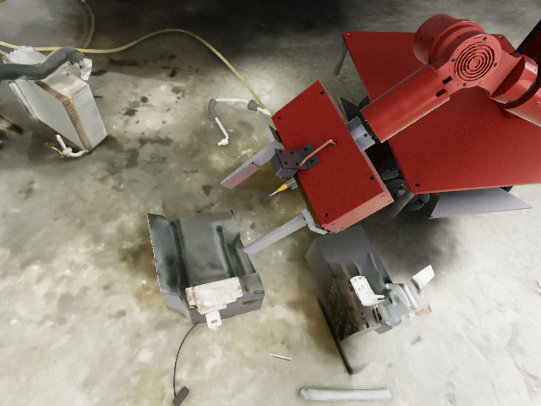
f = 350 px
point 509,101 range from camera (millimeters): 394
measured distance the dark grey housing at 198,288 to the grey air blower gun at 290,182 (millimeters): 431
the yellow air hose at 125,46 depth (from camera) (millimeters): 1237
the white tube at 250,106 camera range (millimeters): 1122
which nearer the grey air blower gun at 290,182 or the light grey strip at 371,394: light grey strip
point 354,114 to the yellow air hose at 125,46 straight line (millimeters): 842
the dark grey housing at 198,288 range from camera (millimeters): 723
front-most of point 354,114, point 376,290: point 376,290
